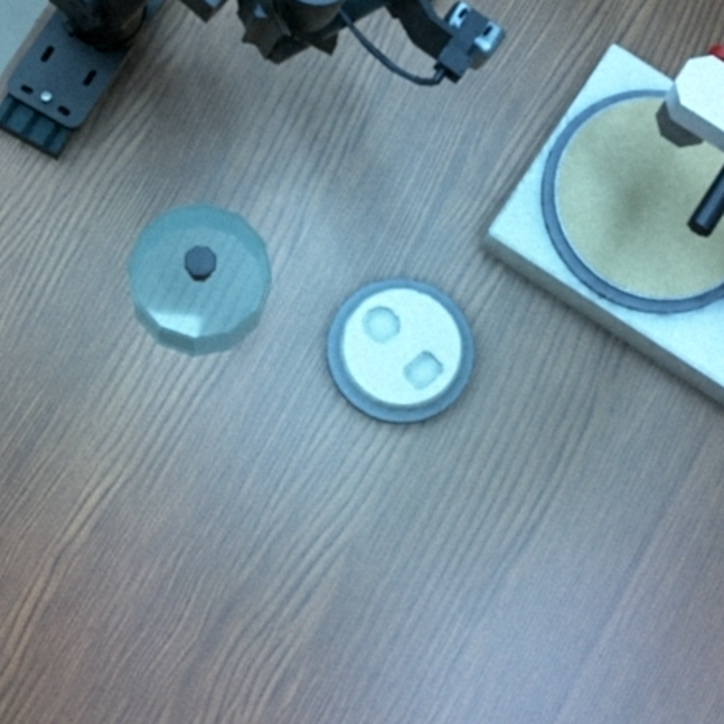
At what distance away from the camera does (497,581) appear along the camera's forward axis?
141.0 centimetres

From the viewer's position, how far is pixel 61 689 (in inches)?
53.48

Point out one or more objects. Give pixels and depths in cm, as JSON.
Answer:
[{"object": "machine", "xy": [639, 207], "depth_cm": 143.0}, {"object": "translucent lid", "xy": [227, 264], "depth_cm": 139.0}]

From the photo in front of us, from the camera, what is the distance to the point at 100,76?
144.3 cm

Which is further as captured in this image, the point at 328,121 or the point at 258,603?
the point at 328,121

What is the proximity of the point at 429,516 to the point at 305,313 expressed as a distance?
19.2 cm

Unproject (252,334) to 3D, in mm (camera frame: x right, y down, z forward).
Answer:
(-88, -22, 1435)

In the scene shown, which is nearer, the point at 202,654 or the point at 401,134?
the point at 202,654

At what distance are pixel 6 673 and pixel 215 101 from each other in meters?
0.491

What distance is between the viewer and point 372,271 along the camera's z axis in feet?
4.782

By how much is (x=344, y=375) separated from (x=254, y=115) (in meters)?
0.234

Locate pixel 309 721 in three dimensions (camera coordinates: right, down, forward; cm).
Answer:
(-4.0, 27.5, 137.1)

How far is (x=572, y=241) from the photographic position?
1.418 metres

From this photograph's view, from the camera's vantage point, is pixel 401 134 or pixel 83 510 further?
pixel 401 134

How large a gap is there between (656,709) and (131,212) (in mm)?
574

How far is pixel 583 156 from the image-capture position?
143.6cm

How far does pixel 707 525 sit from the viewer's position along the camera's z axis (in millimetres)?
1437

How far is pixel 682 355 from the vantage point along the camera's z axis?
1.421 metres
